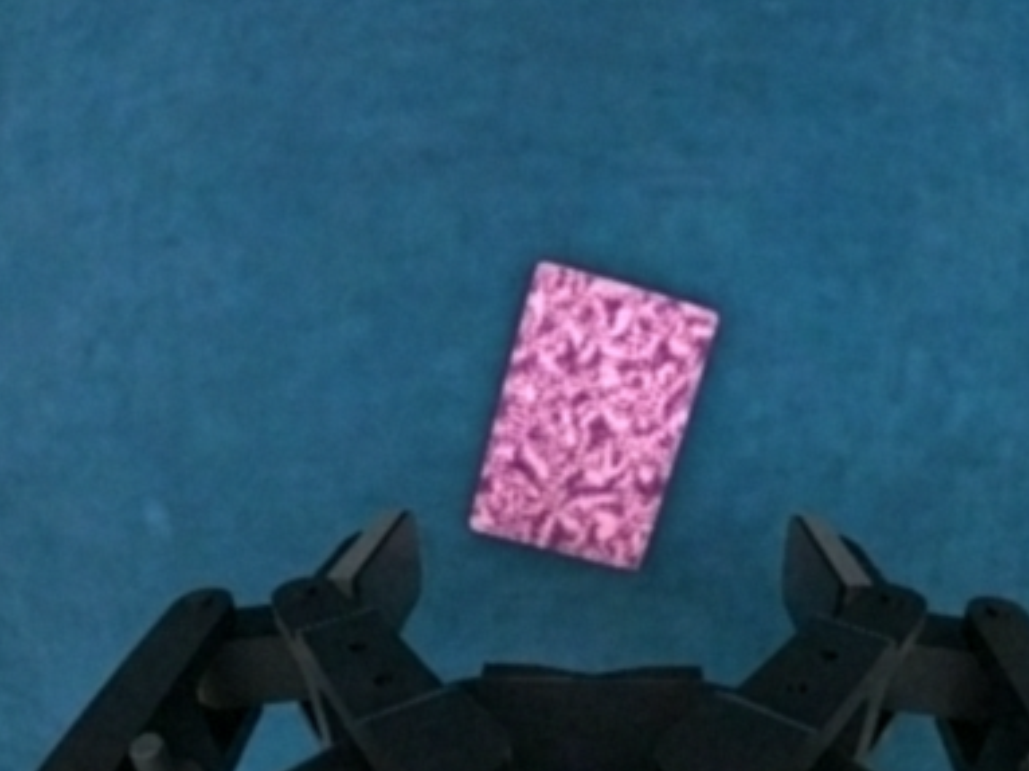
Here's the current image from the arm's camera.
The real width of the pink card seen at x=581, y=482 is roughly 0.057 m.
The object referred to as the pink card seen at x=581, y=482 is roughly 0.087 m long.
The distance between the lens and the pink card seen at x=581, y=482 is 0.210 m.
